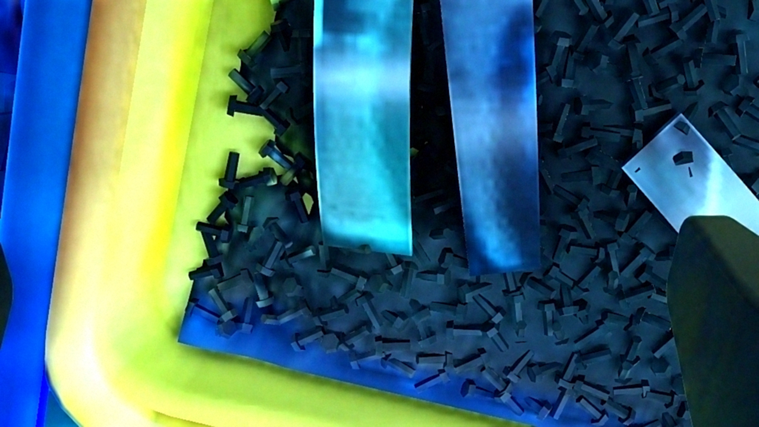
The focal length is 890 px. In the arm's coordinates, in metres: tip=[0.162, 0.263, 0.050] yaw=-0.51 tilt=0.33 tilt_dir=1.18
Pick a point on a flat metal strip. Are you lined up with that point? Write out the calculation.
Flat metal strip: at (696, 195)
Spot straight below the gripper: (372, 122)
Error right in the picture ≈ 0.058 m
Error up in the picture ≈ -0.013 m
Picture right, in the arm's axes = (cos(yaw), sin(yaw)) = (cos(-0.51), sin(-0.51)) = (0.873, -0.488)
Picture up, in the arm's axes = (-sin(yaw), cos(yaw)) = (0.488, 0.873)
Move = error right × picture right + error up × picture up = 0.058 × (0.873, -0.488) + (-0.013) × (0.488, 0.873) = (0.044, -0.040) m
New position = tip + move = (0.162, 0.263) + (0.044, -0.040) = (0.206, 0.223) m
Distance to move = √(0.044² + (-0.040)²) = 0.059 m
Lined up (within 0.02 m)? 0.059 ≥ 0.02, so no
